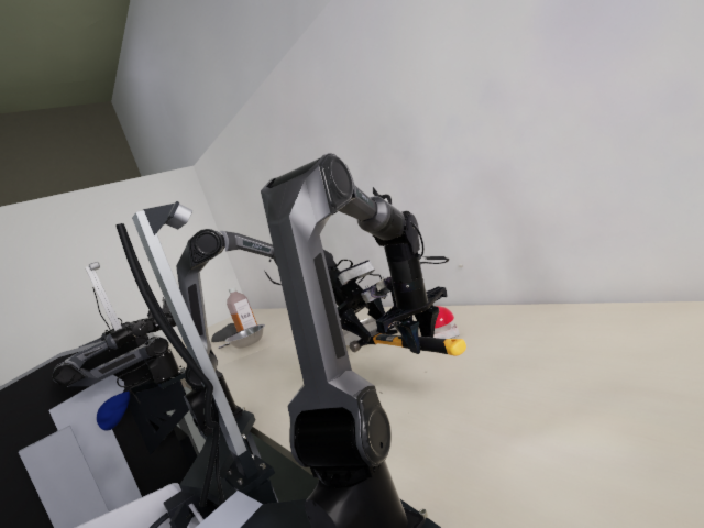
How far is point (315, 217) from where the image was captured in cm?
46.1

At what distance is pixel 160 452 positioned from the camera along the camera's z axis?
1.621m

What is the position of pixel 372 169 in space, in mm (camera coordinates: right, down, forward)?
(67, -310, 1381)

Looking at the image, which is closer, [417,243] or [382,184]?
[417,243]

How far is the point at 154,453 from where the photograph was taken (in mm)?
1611

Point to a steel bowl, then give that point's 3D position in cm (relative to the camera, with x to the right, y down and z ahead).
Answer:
(237, 342), at (-46.1, 31.6, 168.1)

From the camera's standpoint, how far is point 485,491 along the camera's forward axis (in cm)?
51.3

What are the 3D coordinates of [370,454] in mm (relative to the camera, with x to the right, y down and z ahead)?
(17, 184, 403)

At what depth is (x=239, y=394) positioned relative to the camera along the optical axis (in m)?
1.180

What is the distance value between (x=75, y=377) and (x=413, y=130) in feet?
4.282

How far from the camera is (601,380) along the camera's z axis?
0.654m

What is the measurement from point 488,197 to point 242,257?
182.8 cm

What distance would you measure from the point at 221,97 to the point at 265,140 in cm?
41.7

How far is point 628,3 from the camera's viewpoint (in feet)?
2.374

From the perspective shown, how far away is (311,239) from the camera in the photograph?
45.8cm

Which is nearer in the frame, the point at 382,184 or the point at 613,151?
the point at 613,151

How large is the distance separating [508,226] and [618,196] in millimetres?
261
